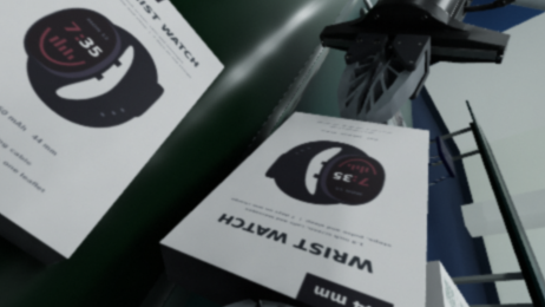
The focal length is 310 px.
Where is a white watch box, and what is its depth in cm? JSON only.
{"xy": [254, 233], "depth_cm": 13.1}
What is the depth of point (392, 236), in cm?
12.6
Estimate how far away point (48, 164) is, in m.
0.121
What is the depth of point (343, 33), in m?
0.288
